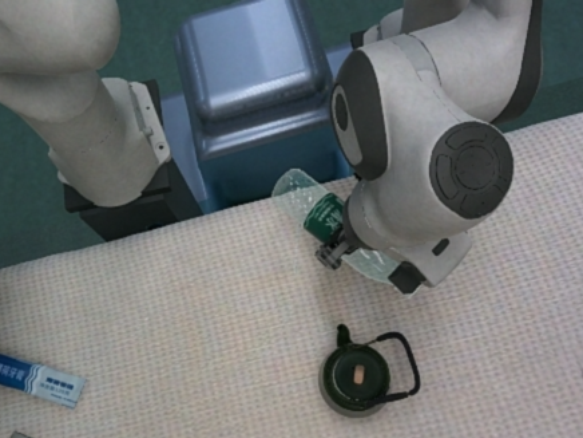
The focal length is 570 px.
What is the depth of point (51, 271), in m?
0.88
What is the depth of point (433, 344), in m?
0.77
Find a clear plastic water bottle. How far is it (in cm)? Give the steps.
Location: (322, 209)
Endpoints: (295, 219), (322, 186)
Size in pixels = √((322 − 295)² + (219 − 186)²) = 43 px
Physical size ≈ 5.6 cm
Depth = focal length × physical size / size in pixels = 570 × 5.6 / 43 = 74.2 cm
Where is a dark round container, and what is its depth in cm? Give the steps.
Location: (369, 409)
Endpoints: (319, 367), (419, 380)
Size in pixels = √((419 − 319)² + (380 − 367)²) = 101 px
Physical size ≈ 12.7 cm
Depth = focal length × physical size / size in pixels = 570 × 12.7 / 101 = 71.7 cm
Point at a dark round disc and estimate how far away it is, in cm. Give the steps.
Location: (357, 373)
Endpoints: (359, 350), (359, 400)
Size in pixels = 400 − 350 = 50 px
Physical size ≈ 6.1 cm
Depth = focal length × physical size / size in pixels = 570 × 6.1 / 50 = 69.5 cm
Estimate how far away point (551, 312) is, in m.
0.76
